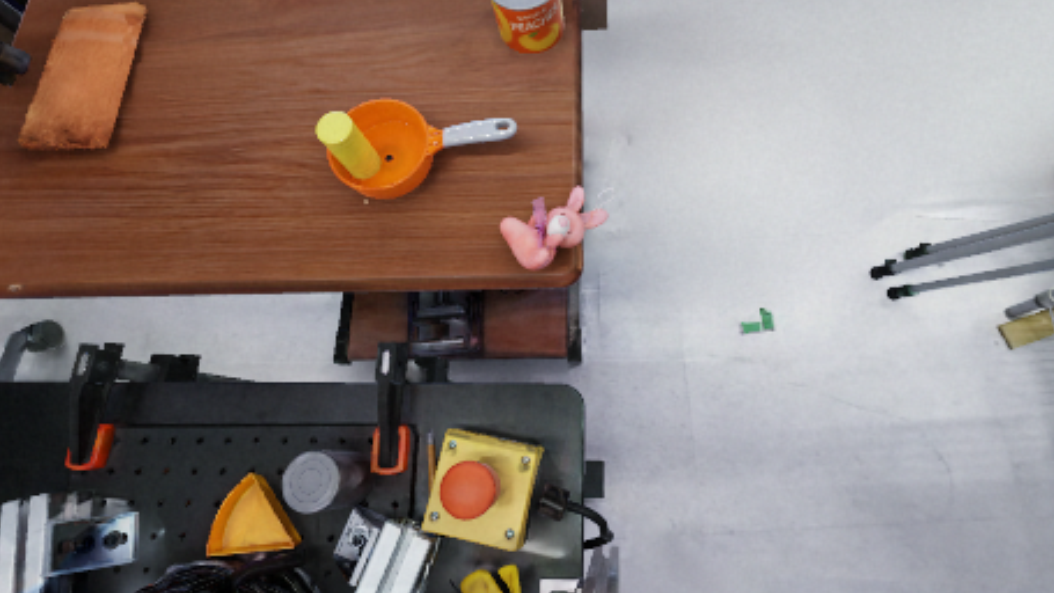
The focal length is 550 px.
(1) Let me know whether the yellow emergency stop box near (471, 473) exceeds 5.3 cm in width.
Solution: Yes
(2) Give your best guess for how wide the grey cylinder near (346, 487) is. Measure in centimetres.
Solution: 3.9
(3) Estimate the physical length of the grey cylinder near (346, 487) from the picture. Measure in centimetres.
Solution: 6.9
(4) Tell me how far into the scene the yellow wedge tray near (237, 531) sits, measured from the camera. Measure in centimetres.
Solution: 44.5
